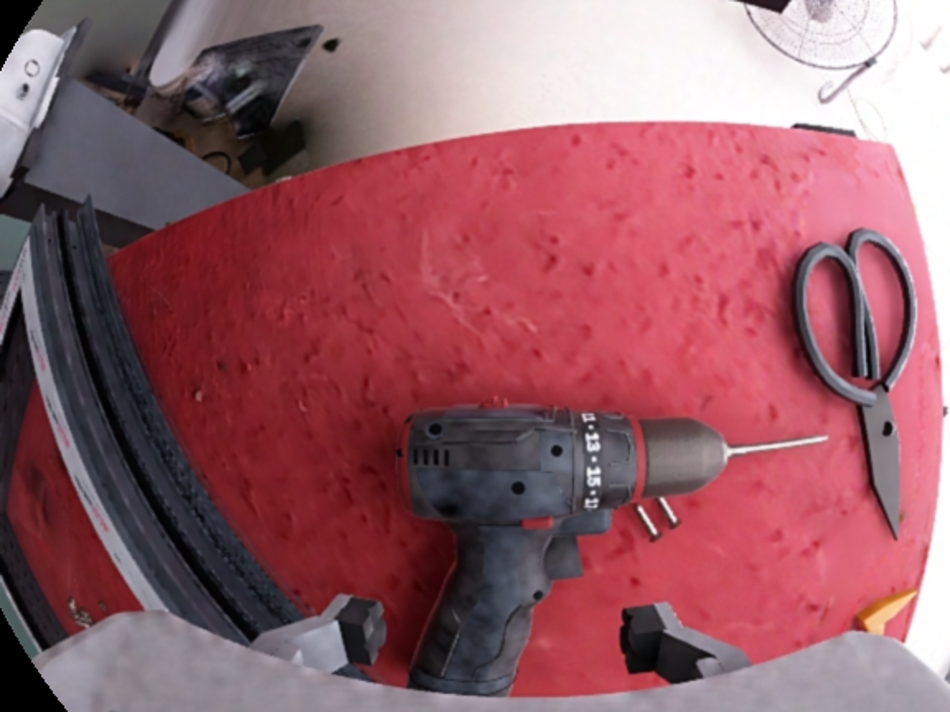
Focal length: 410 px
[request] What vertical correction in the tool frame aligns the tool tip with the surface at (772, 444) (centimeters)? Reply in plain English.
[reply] Viewed through the wrist-mounted camera, the surface at (772, 444) is displaced vertically from the gripper's boresight by 4.4 cm up.
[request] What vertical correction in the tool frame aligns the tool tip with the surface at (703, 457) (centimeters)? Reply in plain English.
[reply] Viewed through the wrist-mounted camera, the surface at (703, 457) is displaced vertically from the gripper's boresight by 4.6 cm up.
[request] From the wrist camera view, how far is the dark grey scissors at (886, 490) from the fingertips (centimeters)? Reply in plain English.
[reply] Distance from the claw tips to the dark grey scissors is estimated at 26.2 cm.
